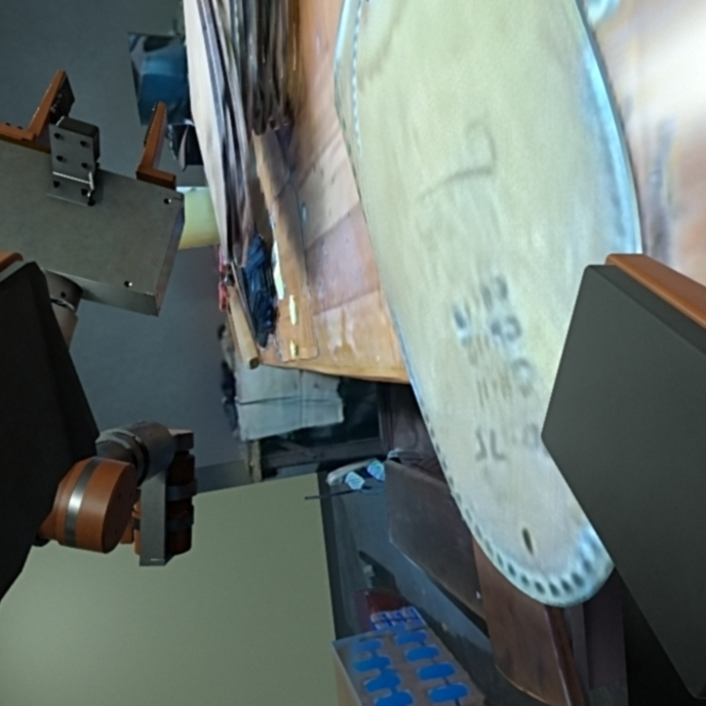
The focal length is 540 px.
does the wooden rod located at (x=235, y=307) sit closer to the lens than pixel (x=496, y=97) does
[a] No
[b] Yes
[a] No
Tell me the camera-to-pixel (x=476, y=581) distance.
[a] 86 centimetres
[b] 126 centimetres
[a] 86 centimetres
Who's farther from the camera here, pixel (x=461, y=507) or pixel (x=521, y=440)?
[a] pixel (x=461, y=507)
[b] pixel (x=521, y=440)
[a] pixel (x=461, y=507)
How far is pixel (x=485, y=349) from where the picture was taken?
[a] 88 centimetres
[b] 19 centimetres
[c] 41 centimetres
[b] 19 centimetres
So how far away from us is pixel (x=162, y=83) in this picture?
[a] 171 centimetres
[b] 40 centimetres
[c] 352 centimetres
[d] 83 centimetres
[d] 83 centimetres
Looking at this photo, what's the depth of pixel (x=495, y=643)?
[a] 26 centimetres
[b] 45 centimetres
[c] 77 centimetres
[c] 77 centimetres
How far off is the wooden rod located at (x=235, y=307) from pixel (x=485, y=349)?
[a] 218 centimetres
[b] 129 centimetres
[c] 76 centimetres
[c] 76 centimetres
